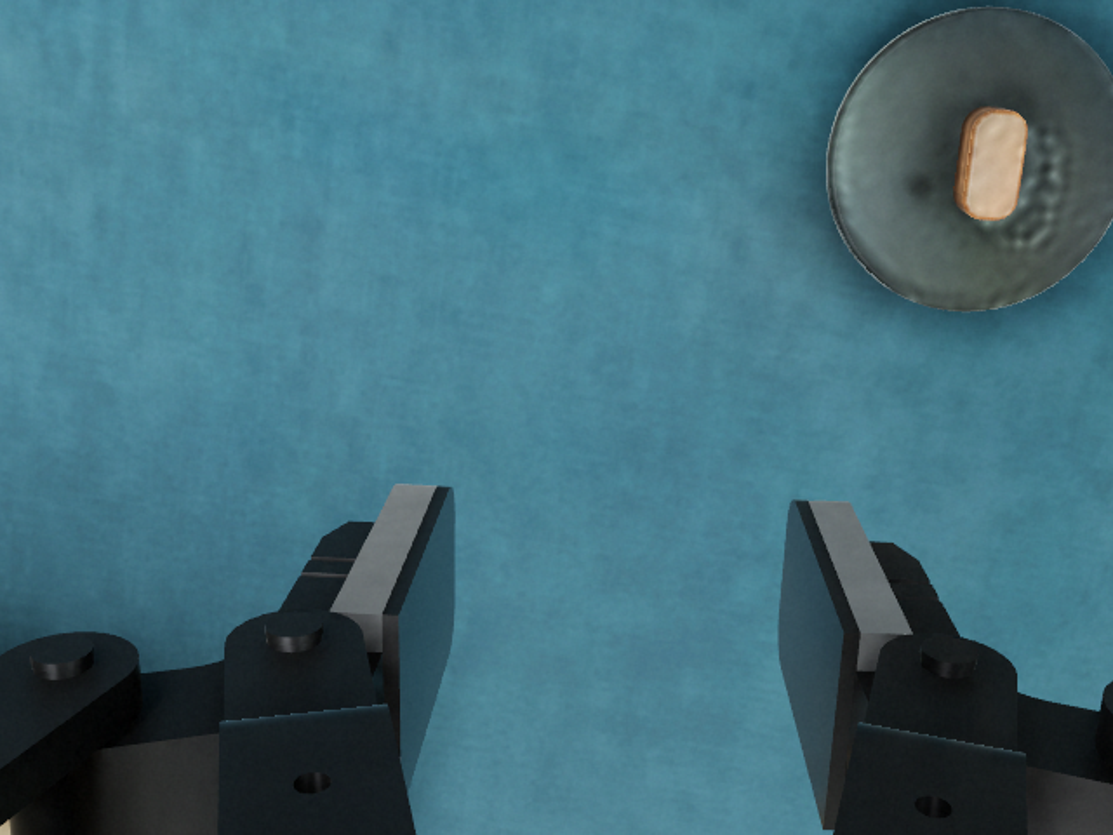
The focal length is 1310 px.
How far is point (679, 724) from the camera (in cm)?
32.8
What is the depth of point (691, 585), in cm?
31.6
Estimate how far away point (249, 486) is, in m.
0.31
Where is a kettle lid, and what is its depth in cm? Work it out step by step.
Pixel: (1007, 190)
Edges: (978, 6), (978, 311)
Apparent size = 311 − 6 = 305 px
Actual size ≈ 6.2 cm
Distance from the camera = focal length × actual size / apparent size = 1310 × 6.2 / 305 = 26.6 cm
